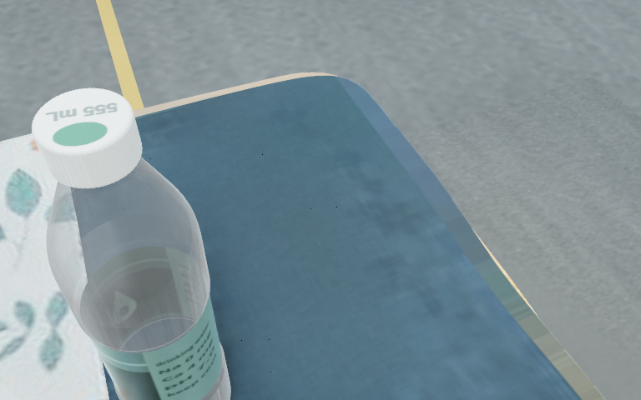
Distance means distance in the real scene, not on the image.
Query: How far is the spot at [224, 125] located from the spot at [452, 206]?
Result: 19.8 cm
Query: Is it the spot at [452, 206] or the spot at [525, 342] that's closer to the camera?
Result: the spot at [525, 342]
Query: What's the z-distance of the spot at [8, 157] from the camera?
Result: 50.0 cm
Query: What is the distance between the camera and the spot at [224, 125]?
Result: 53.6 cm
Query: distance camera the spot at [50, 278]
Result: 43.0 cm
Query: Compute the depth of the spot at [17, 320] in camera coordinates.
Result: 40.9 cm
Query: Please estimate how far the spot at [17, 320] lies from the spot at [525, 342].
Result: 32.3 cm
